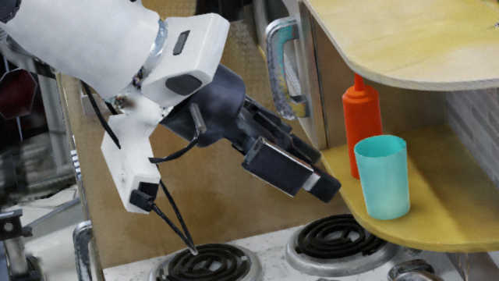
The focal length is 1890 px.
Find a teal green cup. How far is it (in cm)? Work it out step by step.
Position in the image: (381, 154)
Edges: (379, 135), (386, 219)
Span in the image = √((386 − 379)² + (219 − 135)²) = 84 px
Real span ≈ 7.9 cm
Distance from the camera = focal length × real span / span in the image = 1890 × 7.9 / 84 = 177.8 cm
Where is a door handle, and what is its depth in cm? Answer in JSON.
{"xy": [295, 45], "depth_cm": 190.0}
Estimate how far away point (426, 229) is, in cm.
171.3
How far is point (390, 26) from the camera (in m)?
1.696
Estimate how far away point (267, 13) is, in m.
2.104
